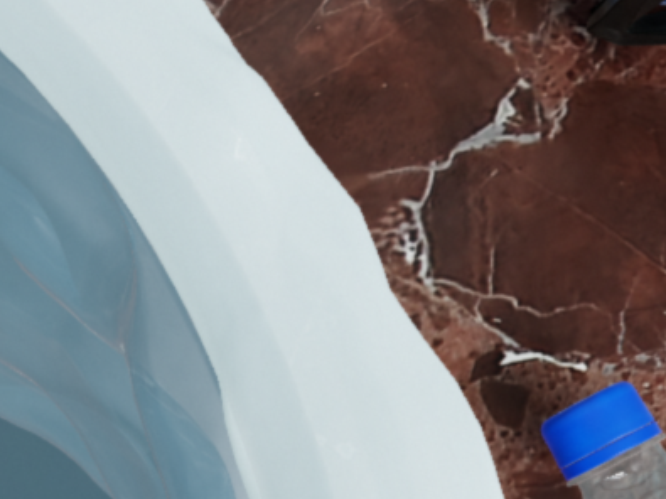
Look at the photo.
Prompt: Compared with point (663,107), is point (633,415) closer to the camera? Reply YES or NO.
Response: YES

Prompt: Camera-to-point (489,159) range in mm? Digits only.
Response: 383

Prompt: For this image, determine the depth of point (592,321). Report lengths in mm. Digits only.
Response: 367

Prompt: What's the distance to point (432,187) from the camera position in mm? Digits only.
Response: 381

Prompt: please estimate depth for point (641,29)
Report lengths in mm. Digits only.
Response: 368

Prompt: Can you measure point (489,159) to point (633,415) in mm? Digits only.
Response: 108

